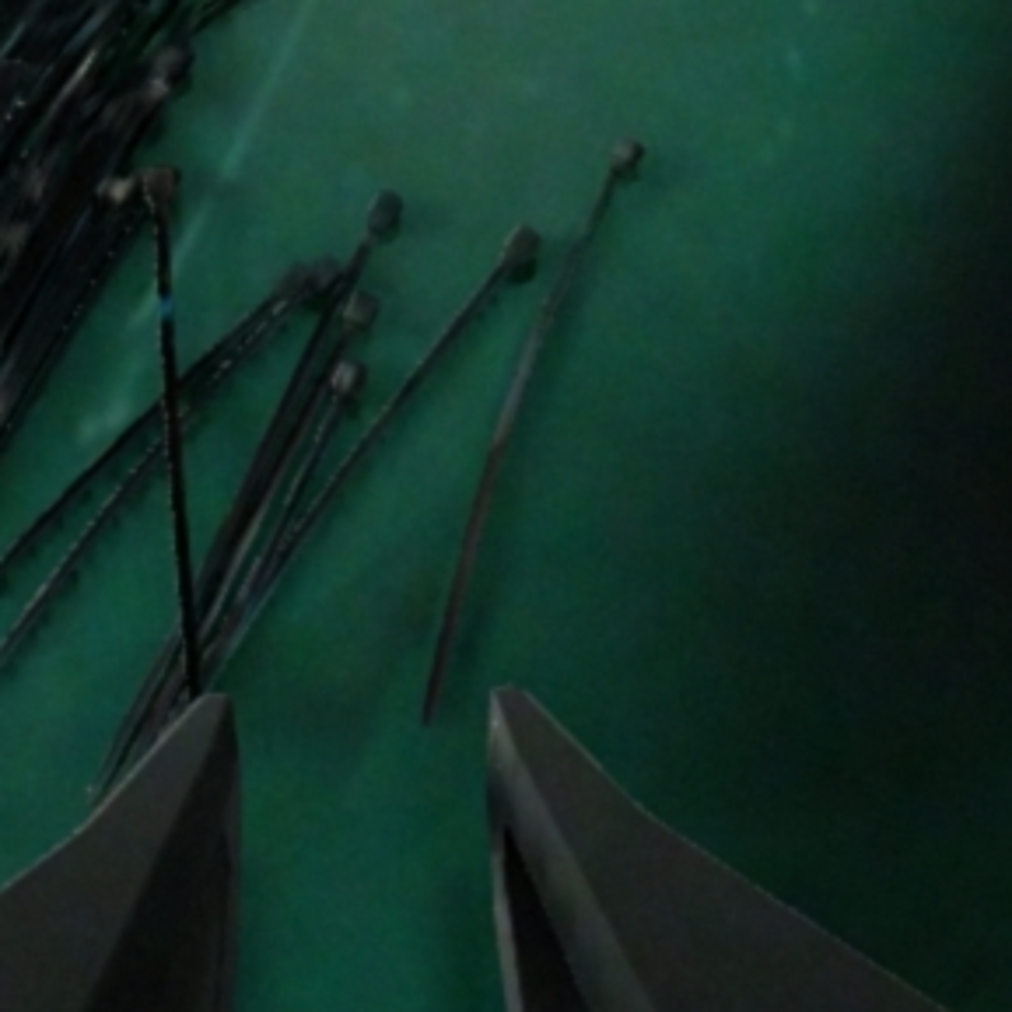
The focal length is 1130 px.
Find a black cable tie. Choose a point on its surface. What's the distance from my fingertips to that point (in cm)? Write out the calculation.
Where the fingertips would meet: at (362, 735), depth ≈ 11.9 cm
Black cable tie: at (159, 194), depth ≈ 14.2 cm
Forward = object depth - fingertip depth = 14.2 - 11.9 = 2.3 cm
Right of the fingertips ≈ -2.7 cm
Down from the fingertips ≈ -6.7 cm
Distance = √(forward² + right² + down²) = √(2.3² + (-2.7)² + (-6.7)²) = 7.6 cm
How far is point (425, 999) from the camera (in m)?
0.152
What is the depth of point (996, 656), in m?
0.151
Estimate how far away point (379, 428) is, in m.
0.148
